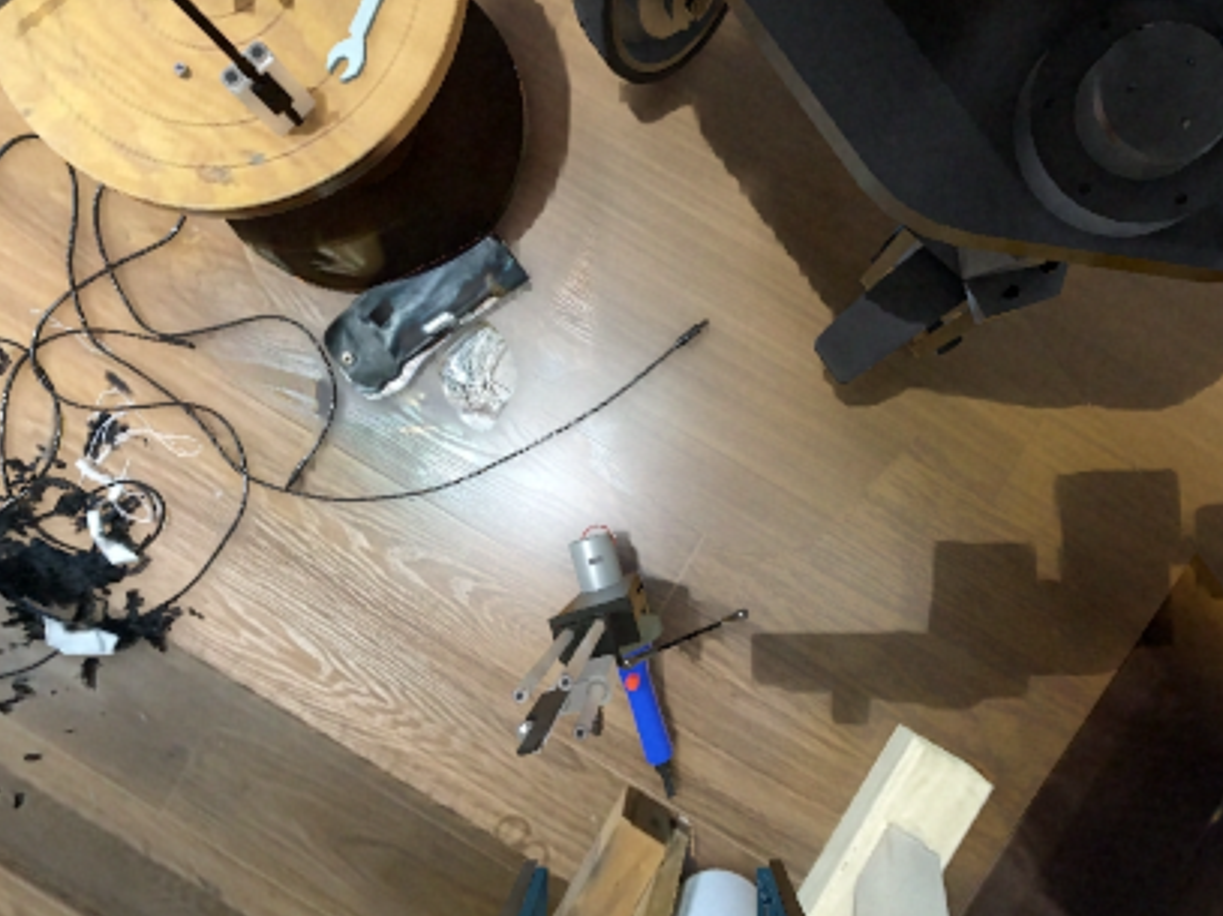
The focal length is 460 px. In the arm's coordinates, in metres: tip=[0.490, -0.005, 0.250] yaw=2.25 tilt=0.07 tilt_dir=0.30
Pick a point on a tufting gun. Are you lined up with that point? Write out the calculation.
Tufting gun: pixel (623, 638)
Going straight down, the gripper lands at: (667, 607)
Offset right in the image ≈ -0.030 m
Offset up in the image ≈ 0.007 m, ignoring height (the point only appears below the landing spot because of the viewpoint)
Image right, in the arm's axes = (cos(yaw), sin(yaw)) = (cos(2.25), sin(2.25)) = (-0.628, 0.778)
Image up, in the arm's axes = (-sin(yaw), cos(yaw)) = (-0.778, -0.628)
Move = offset right * image right + offset up * image up = -0.030 * (-0.628, 0.778) + 0.007 * (-0.778, -0.628) = (0.013, -0.028) m
Target = tip + move = (0.490, -0.005) + (0.013, -0.028) = (0.503, -0.033) m
Length of the move = sqrt(0.013^2 + (-0.028)^2) = 0.031 m
Lined up (within 0.02 m)? 0.031 >= 0.02, so no
